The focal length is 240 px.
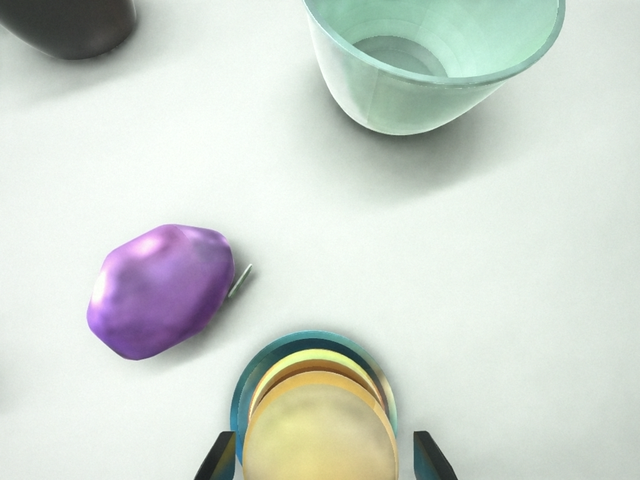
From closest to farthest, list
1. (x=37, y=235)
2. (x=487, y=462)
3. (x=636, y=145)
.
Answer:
(x=487, y=462) → (x=37, y=235) → (x=636, y=145)

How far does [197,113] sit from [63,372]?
0.708 feet

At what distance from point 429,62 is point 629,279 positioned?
242 mm

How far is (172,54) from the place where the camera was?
22.7 centimetres

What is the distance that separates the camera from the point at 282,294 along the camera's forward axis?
0.578ft

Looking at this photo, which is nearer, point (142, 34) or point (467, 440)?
point (467, 440)

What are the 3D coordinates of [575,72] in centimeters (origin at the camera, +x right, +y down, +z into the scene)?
(24.6, -16.1, 23.2)

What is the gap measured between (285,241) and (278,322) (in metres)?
0.06

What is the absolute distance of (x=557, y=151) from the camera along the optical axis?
21.0 cm

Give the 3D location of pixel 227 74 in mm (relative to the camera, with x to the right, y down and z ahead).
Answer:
(-86, -154, 223)

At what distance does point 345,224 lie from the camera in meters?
0.19

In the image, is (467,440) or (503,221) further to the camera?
(503,221)

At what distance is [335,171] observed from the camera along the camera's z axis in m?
0.20

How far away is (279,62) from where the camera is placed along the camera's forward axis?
0.746 feet

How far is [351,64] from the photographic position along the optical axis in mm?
137

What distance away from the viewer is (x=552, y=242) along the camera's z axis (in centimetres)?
19.0

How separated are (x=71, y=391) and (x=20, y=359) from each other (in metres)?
0.04
